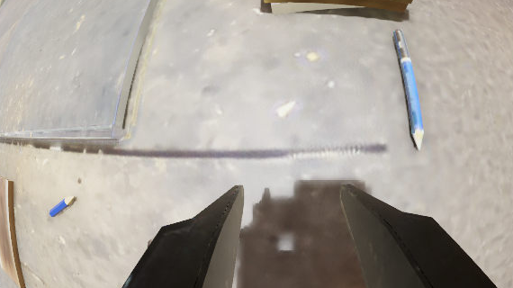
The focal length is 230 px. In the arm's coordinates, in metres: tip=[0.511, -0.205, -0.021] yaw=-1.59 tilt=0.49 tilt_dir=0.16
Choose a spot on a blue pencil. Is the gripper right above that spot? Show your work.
Blue pencil: pixel (418, 122)
Going straight down, the gripper lands at: (293, 188)
Offset right in the image: about 0.082 m
Offset up in the image: about 0.037 m
Image right, in the arm's axes = (cos(yaw), sin(yaw)) = (cos(-1.59), sin(-1.59)) = (-0.019, -1.000)
Image up, in the arm's axes = (-sin(yaw), cos(yaw)) = (1.000, -0.019)
Move = offset right * image right + offset up * image up = 0.082 * (-0.019, -1.000) + 0.037 * (1.000, -0.019) = (0.035, -0.083) m
Goal = tip + move = (0.511, -0.205) + (0.035, -0.083) = (0.546, -0.288) m
Length of the move = sqrt(0.035^2 + (-0.083)^2) = 0.090 m
Lined up (within 0.02 m)? 0.090 >= 0.02, so no
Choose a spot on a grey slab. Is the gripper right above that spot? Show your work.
Grey slab: pixel (99, 27)
Going straight down, the gripper lands at: (293, 188)
Offset right in the image: about -0.200 m
Offset up in the image: about 0.147 m
Image right, in the arm's axes = (cos(yaw), sin(yaw)) = (cos(-1.59), sin(-1.59)) = (-0.019, -1.000)
Image up, in the arm's axes = (-sin(yaw), cos(yaw)) = (1.000, -0.019)
Move = offset right * image right + offset up * image up = -0.200 * (-0.019, -1.000) + 0.147 * (1.000, -0.019) = (0.151, 0.197) m
Goal = tip + move = (0.511, -0.205) + (0.151, 0.197) = (0.662, -0.008) m
Length of the move = sqrt(0.151^2 + 0.197^2) = 0.248 m
Lined up (within 0.02 m)? 0.248 >= 0.02, so no
